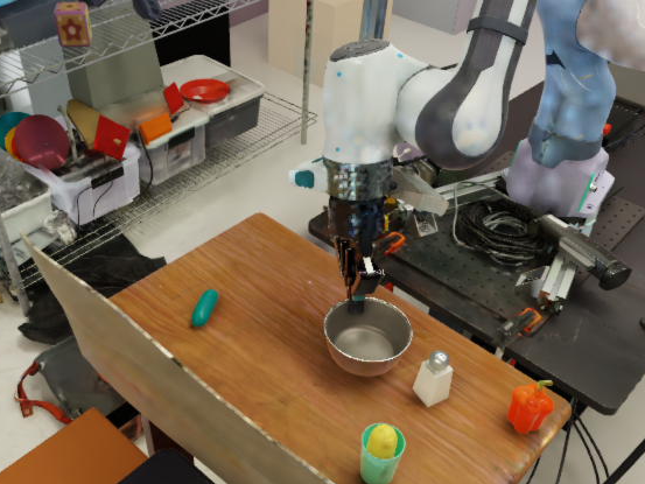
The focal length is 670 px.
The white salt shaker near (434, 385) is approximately 0.042 metres in width.
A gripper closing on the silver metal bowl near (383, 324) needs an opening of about 0.118 metres.
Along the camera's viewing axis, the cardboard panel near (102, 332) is 0.869 metres out.
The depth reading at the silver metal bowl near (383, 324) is 0.947 metres.
